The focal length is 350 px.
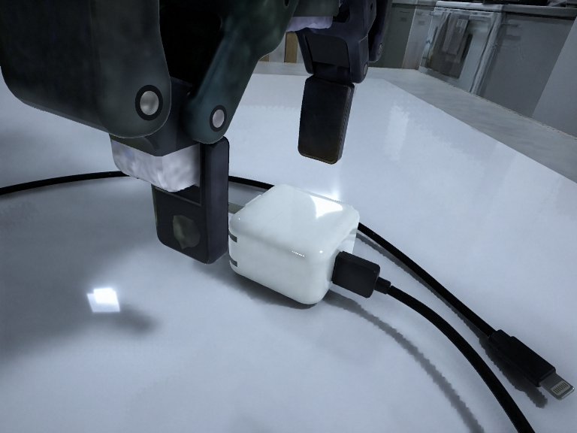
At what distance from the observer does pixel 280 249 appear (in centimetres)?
13.0

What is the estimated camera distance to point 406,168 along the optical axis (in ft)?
0.872

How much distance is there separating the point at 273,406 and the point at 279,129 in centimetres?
25.4

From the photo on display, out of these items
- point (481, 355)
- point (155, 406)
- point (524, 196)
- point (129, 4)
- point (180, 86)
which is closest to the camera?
point (129, 4)

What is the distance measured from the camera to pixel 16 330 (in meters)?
0.121

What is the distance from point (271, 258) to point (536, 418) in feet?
0.324

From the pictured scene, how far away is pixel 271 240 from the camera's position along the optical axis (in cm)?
13.1

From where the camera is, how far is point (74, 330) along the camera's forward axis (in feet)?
0.402

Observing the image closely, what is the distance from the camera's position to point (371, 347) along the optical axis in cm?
12.6

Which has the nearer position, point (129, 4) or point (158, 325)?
point (129, 4)

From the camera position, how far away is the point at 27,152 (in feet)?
0.778

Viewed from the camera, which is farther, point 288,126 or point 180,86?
point 288,126

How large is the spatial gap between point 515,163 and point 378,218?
169 millimetres

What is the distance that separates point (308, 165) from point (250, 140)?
62 mm

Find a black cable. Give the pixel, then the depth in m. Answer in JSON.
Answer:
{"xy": [522, 359], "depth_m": 0.118}

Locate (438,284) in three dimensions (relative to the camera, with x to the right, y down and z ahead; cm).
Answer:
(6.5, 3.0, 15.2)

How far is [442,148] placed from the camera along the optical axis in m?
0.309

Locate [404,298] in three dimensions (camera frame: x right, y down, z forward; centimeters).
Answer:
(4.2, 3.0, 12.7)

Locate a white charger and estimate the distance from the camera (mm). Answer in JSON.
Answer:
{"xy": [282, 245], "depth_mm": 129}
